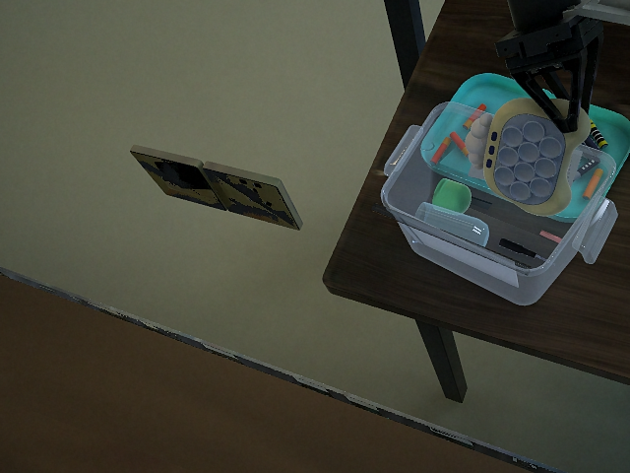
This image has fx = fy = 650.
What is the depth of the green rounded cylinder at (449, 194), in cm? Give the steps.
Physical size ≈ 4.6 cm
Edges: (435, 190), (470, 201)
Apparent size = sqrt((470 - 435)^2 + (201 - 190)^2) = 37 px
Depth = focal length * physical size / apparent size = 650 * 4.6 / 37 = 80.8 cm
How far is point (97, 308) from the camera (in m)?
1.803
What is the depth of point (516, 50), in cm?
54.8
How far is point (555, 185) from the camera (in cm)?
62.2
